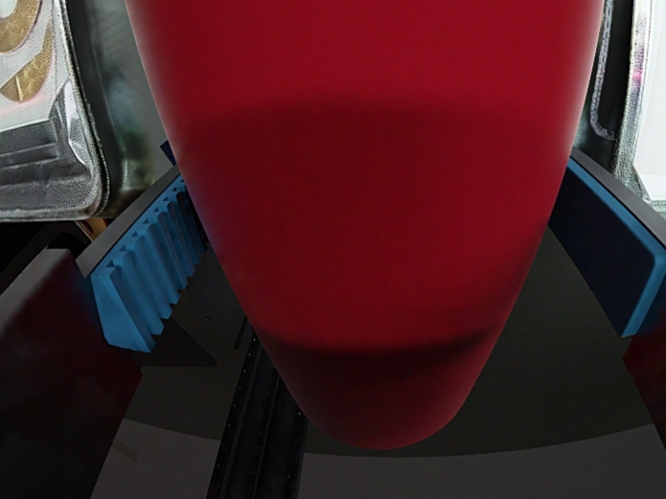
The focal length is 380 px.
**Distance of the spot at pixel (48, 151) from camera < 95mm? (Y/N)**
N

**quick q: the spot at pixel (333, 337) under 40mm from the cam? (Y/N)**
N

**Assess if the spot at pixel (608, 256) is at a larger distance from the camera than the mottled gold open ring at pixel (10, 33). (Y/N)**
N

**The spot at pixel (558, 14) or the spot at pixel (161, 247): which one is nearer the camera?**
The spot at pixel (558, 14), I think.

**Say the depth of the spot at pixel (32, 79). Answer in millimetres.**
Approximately 172mm.

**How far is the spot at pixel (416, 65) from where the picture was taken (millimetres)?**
Somewhere near 28mm.

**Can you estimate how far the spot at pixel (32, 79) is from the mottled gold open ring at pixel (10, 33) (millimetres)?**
Estimated: 37mm.

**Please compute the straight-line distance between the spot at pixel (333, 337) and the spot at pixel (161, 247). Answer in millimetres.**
34mm

